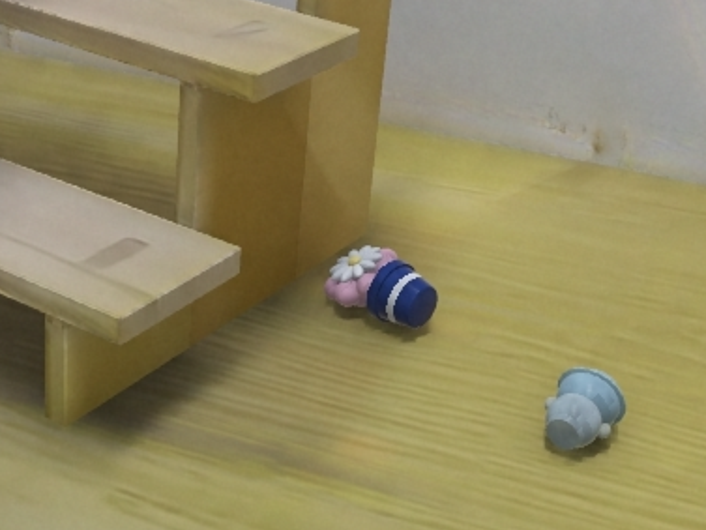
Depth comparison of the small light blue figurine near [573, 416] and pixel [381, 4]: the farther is pixel [381, 4].
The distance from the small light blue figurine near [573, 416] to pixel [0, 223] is 0.193 m.
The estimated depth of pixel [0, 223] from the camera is 0.465 m.
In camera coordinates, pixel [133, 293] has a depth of 0.433 m.
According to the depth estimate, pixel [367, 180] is 0.582 m from the camera.
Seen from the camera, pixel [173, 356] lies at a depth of 0.495 m.
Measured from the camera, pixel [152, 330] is 0.479 m away.
